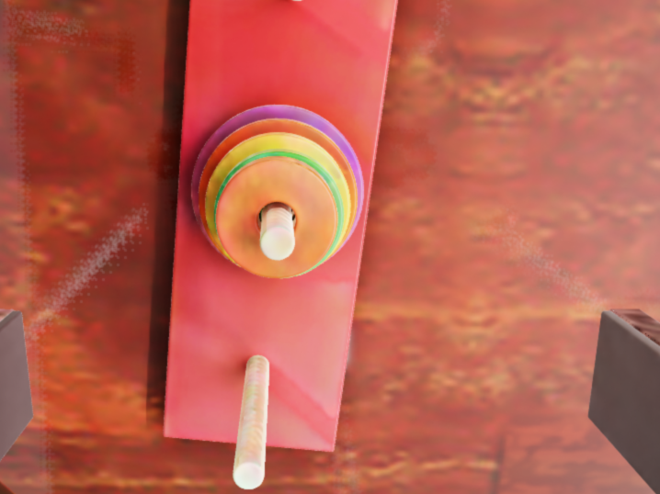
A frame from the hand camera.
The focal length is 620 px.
If I drew a straight line from the orange hanoi block at pixel (311,212) to the spot at pixel (460,329), how long would it be (cm)?
=> 9.2
How far is the spot at pixel (123,205) located from the spot at pixel (605,382) (cm)?
=> 15.3
So how far away from us is the spot at pixel (460,329) in this picture (cm)?
=> 22.2
